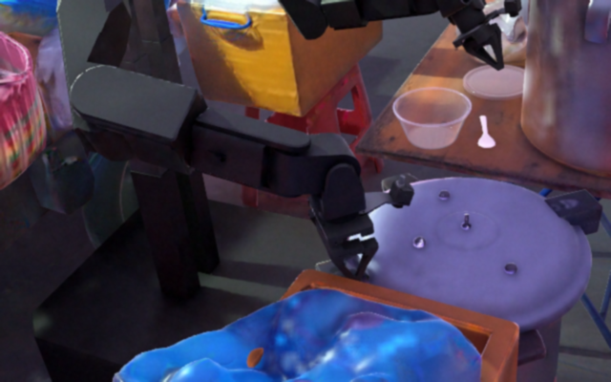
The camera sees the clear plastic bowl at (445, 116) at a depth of 150.1 cm.
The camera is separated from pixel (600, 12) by 116.2 cm.
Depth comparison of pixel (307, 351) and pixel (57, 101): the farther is pixel (57, 101).
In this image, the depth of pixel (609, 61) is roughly 121.8 cm.
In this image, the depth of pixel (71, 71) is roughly 107.5 cm.
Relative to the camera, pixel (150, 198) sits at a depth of 175.1 cm.
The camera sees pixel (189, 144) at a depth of 103.6 cm.
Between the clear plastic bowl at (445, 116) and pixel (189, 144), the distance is 62.6 cm.
